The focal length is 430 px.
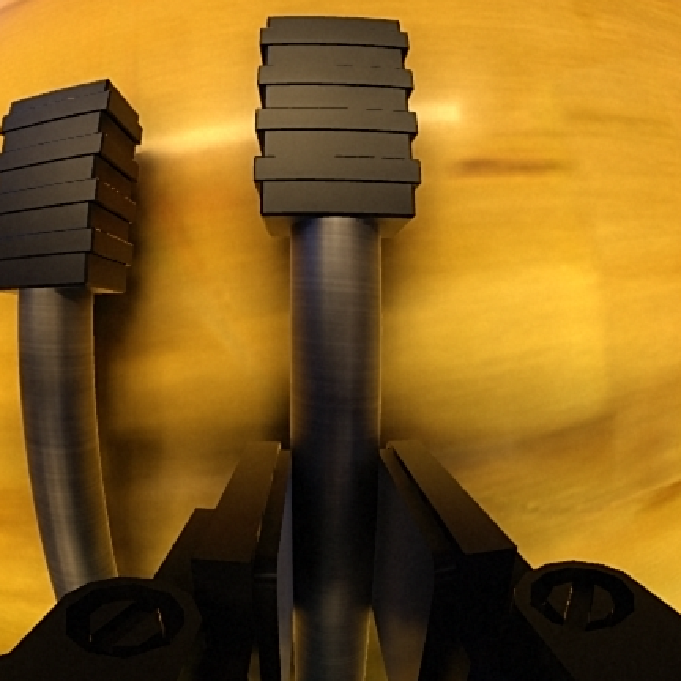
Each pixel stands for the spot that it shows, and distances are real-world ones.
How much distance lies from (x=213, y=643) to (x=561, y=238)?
0.096 m

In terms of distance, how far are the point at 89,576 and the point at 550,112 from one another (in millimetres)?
139

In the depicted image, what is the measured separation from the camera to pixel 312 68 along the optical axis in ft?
0.184

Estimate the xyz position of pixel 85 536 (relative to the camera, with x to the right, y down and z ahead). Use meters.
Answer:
(-0.043, 0.035, 0.060)

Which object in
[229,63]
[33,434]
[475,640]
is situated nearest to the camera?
[475,640]

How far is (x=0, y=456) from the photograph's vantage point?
78 millimetres

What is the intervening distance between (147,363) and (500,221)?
79 mm

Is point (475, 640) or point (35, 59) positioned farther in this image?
point (35, 59)

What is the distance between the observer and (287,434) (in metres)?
0.083

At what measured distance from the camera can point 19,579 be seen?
80 millimetres

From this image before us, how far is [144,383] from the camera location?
81 millimetres

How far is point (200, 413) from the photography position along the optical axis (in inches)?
3.22

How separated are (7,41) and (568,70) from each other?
6.04 inches

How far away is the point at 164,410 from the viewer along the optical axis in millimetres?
81

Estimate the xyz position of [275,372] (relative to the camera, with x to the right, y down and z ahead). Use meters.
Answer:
(-0.013, 0.006, 0.083)

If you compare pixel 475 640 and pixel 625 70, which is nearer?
pixel 475 640

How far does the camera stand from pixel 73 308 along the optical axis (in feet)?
0.196
